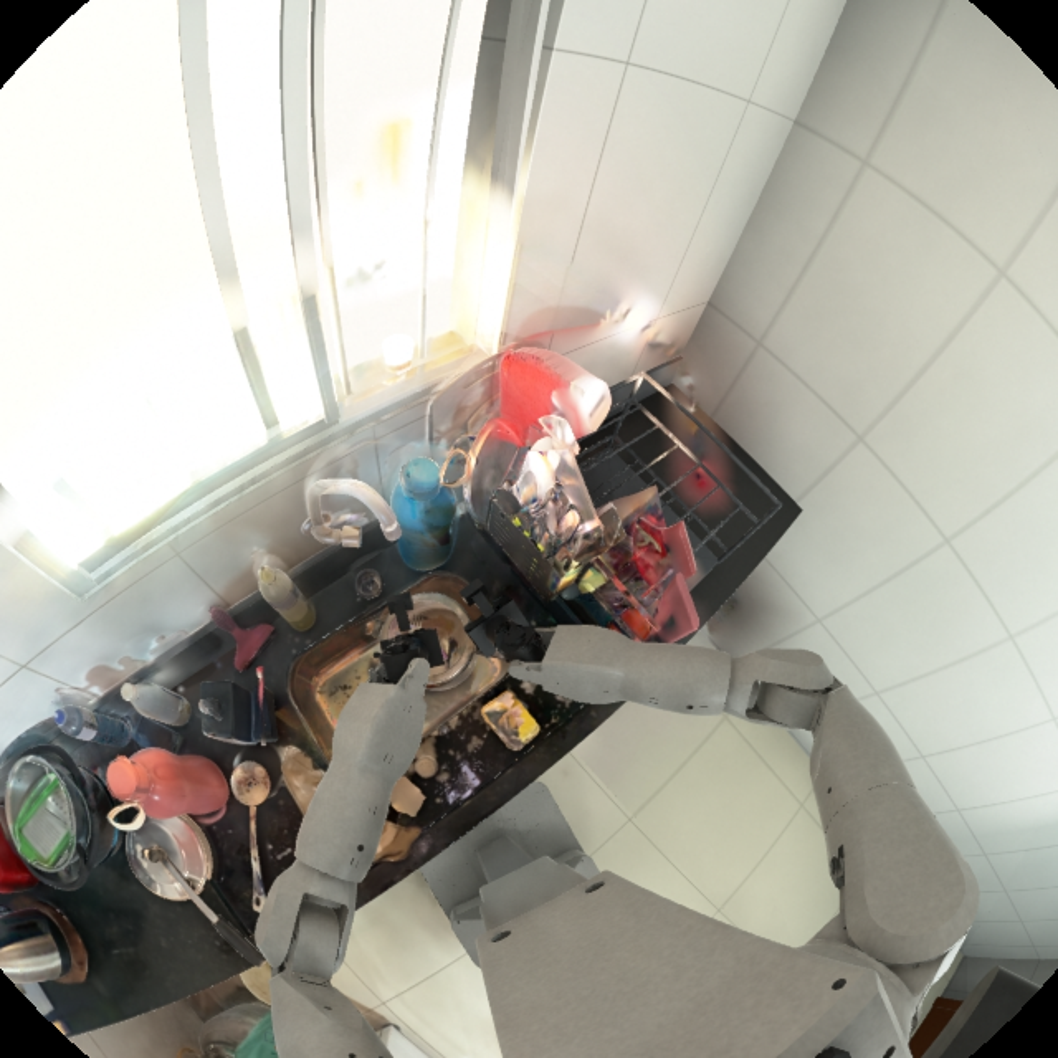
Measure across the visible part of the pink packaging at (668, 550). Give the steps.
True size ~ 11.2 cm
Endpoints: (634, 560), (690, 544)
Apparent size = sqrt((690 - 634)**2 + (560 - 544)**2) = 58 px
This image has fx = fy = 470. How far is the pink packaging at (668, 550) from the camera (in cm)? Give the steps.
Distance from the camera = focal length * true size / apparent size = 470 * 11.2 / 58 = 90.8 cm
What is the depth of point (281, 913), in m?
0.383
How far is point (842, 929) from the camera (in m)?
0.220
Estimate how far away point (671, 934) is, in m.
0.251
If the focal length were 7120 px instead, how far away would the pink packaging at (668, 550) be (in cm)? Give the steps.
Distance from the camera = focal length * true size / apparent size = 7120 * 11.2 / 58 = 1374.9 cm
